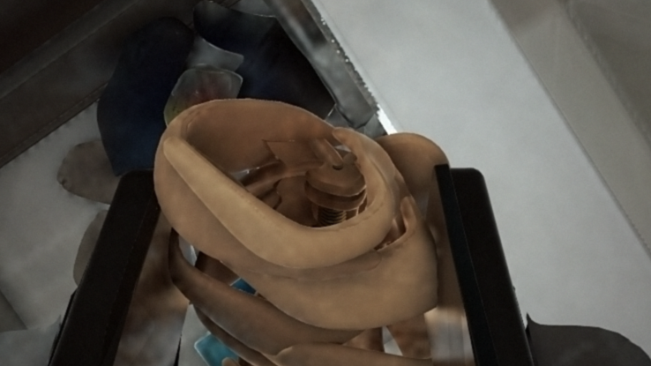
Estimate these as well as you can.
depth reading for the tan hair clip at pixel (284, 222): 7.2 cm
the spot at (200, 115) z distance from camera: 8.3 cm
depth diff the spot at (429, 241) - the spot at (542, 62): -16.9 cm
